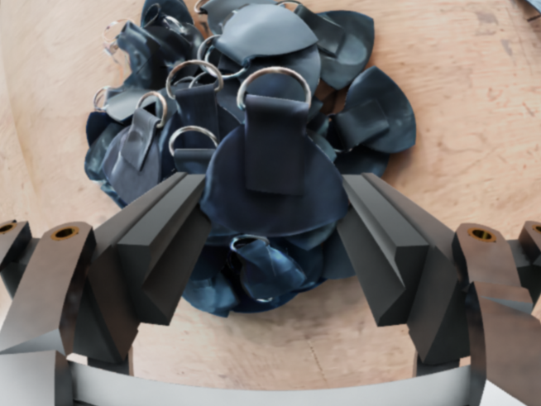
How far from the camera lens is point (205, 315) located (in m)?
0.23

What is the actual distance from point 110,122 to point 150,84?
0.148 ft

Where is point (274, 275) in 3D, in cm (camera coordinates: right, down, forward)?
(0.2, 4.3, 16.9)

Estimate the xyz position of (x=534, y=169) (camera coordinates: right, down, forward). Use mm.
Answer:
(185, -24, 143)

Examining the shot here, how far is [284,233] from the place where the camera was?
0.11 m

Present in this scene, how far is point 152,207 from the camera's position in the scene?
7.2 centimetres

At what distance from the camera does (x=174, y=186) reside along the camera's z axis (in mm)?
89

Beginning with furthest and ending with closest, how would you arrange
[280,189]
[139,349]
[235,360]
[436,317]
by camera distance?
[139,349], [235,360], [280,189], [436,317]

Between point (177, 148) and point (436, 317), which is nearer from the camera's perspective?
point (436, 317)

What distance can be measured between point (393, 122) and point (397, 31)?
5.9cm

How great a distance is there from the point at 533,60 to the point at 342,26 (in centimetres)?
13.9

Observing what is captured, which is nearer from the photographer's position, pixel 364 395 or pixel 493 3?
pixel 364 395

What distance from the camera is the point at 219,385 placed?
26.0 cm

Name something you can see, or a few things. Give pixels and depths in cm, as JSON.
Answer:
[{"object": "leather fob", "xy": [255, 169], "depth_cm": 9.8}]

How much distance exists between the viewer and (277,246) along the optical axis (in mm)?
173

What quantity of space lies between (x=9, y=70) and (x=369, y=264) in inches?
16.00

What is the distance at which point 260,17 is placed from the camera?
0.460 ft

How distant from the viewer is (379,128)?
15.5 cm
